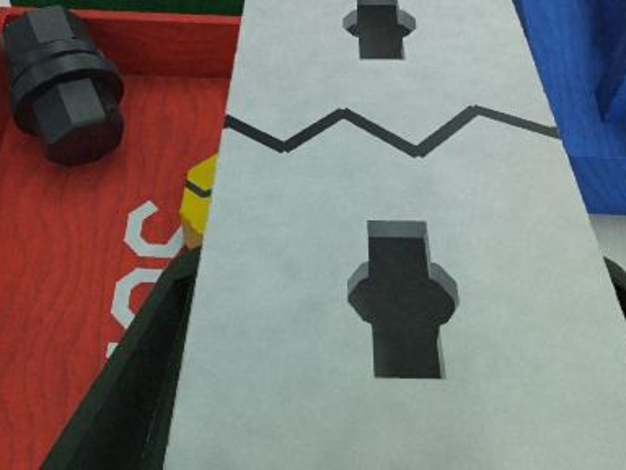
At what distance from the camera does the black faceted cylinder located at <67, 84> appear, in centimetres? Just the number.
25.9

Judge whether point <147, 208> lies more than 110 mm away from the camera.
Yes

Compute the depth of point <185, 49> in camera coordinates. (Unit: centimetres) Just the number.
29.5

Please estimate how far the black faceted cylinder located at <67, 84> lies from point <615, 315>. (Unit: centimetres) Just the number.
20.4

